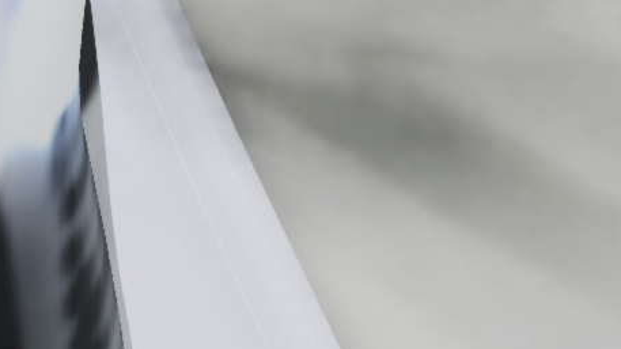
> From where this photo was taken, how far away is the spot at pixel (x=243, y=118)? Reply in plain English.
The distance between the camera and the spot at pixel (x=243, y=118) comes out to 1.52 m.
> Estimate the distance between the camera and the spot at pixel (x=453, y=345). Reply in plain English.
The spot at pixel (x=453, y=345) appears at a camera distance of 1.45 m.
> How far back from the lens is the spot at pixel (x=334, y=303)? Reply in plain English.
Relative to the camera, the spot at pixel (x=334, y=303) sits at a depth of 1.46 m.
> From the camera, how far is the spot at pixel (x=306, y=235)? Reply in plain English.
The picture puts the spot at pixel (x=306, y=235) at a depth of 1.48 m.
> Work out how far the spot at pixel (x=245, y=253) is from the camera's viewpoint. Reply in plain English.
From the viewpoint of this photo, the spot at pixel (x=245, y=253) is 1.47 m away.
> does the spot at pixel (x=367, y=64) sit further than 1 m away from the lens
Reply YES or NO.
YES
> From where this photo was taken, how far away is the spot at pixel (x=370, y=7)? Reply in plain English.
The spot at pixel (x=370, y=7) sits 1.56 m from the camera.
